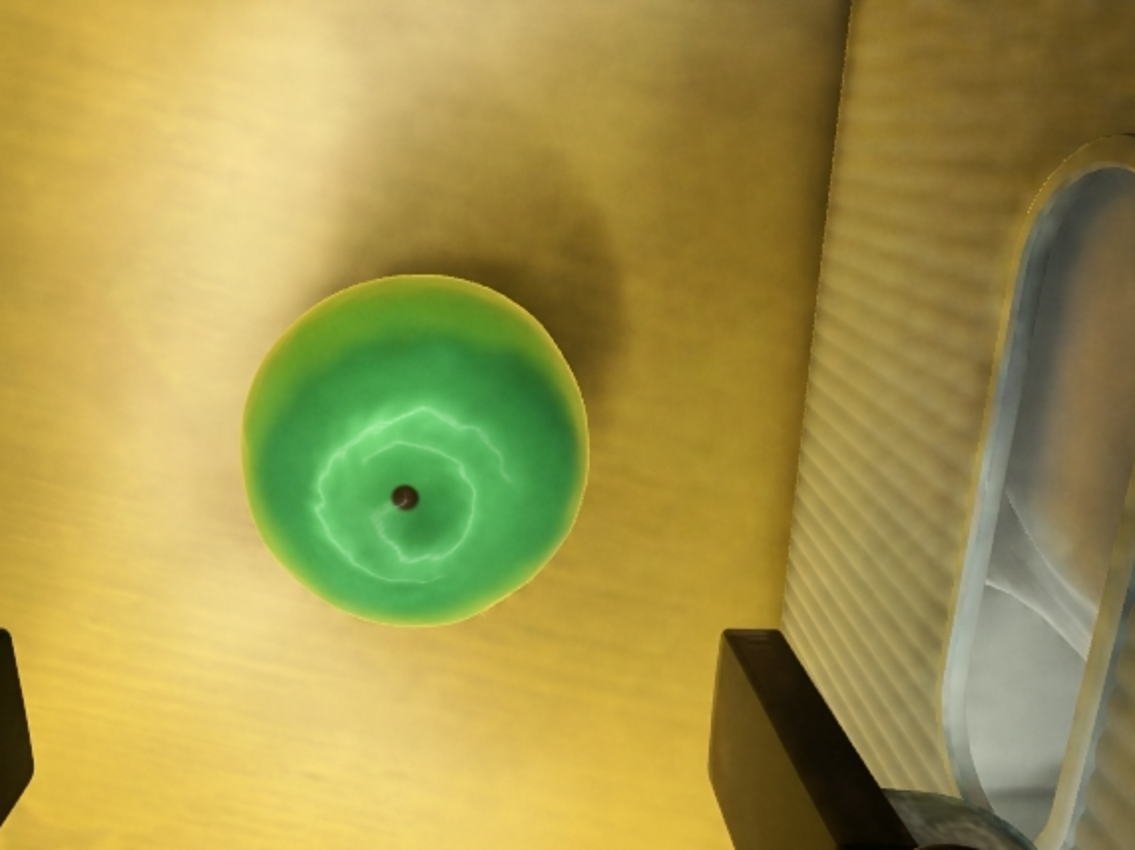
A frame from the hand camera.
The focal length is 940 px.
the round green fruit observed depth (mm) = 186
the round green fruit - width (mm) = 71
